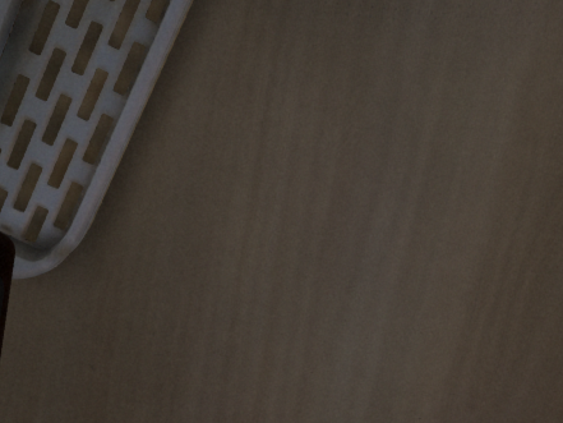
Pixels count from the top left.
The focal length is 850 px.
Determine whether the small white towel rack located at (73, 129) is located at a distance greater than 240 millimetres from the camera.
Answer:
yep
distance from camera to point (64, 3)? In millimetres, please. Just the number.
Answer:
322
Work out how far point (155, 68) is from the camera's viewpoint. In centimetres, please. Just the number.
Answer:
32.7
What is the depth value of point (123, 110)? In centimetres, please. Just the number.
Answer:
33.3
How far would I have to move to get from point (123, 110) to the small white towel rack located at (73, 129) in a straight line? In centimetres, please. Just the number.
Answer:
2.3
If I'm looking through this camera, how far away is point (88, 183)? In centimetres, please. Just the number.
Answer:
34.6
